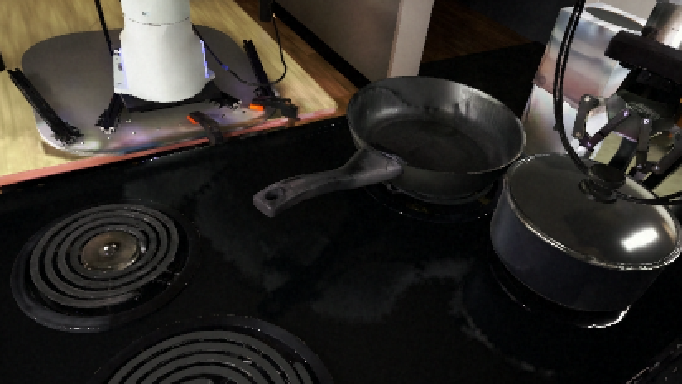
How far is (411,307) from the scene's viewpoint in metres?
0.539

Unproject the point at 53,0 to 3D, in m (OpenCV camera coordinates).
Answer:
(-0.721, -0.481, 1.258)

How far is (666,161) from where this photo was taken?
58.9 centimetres

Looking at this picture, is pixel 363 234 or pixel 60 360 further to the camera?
pixel 363 234

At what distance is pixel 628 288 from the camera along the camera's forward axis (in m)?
0.504

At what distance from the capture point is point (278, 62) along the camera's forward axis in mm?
1152

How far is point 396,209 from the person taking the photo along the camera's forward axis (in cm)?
65.7

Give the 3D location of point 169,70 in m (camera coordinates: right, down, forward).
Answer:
(-0.306, -0.218, 0.888)

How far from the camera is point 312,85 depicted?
108.8cm

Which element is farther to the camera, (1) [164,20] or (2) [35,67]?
(2) [35,67]

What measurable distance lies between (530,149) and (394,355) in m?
0.530

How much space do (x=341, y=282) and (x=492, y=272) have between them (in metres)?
0.186

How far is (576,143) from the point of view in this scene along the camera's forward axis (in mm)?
806

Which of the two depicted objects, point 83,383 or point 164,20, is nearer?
point 83,383

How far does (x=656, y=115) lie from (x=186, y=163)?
60.8 centimetres

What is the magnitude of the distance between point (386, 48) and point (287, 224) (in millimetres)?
2040

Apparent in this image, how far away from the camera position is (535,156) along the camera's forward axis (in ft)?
2.010

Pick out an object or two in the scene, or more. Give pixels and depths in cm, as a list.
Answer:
- dark saucepan (537,264): 52.4 cm
- black frying pan (431,153): 74.3 cm
